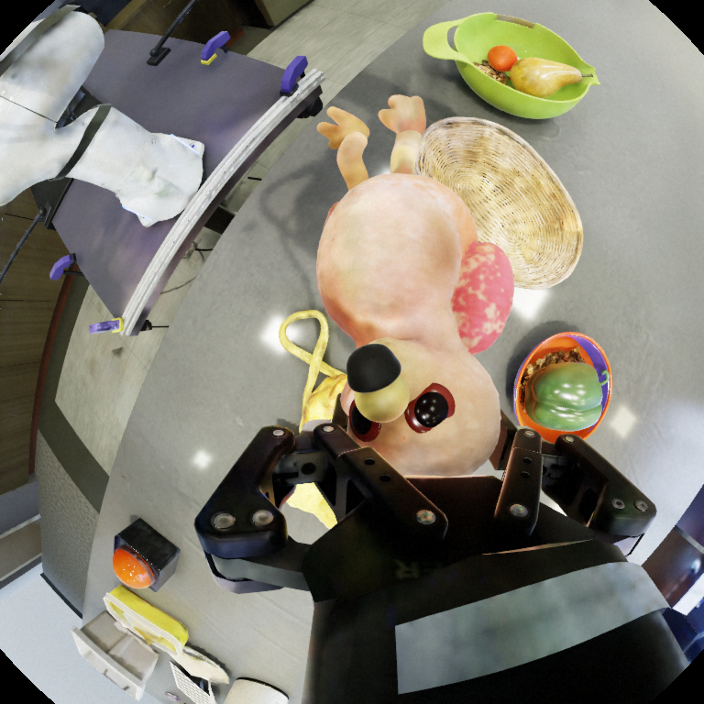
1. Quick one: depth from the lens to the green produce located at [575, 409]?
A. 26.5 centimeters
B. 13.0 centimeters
A
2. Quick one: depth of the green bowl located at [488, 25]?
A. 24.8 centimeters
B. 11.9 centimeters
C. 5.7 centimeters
A
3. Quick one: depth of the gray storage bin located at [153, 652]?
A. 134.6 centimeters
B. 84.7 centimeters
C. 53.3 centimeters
C
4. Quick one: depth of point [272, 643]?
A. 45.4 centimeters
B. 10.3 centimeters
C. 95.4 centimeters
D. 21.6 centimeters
A
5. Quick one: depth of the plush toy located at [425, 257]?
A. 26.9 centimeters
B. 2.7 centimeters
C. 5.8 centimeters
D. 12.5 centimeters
D
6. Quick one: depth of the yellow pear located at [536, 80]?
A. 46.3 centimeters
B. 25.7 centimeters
B
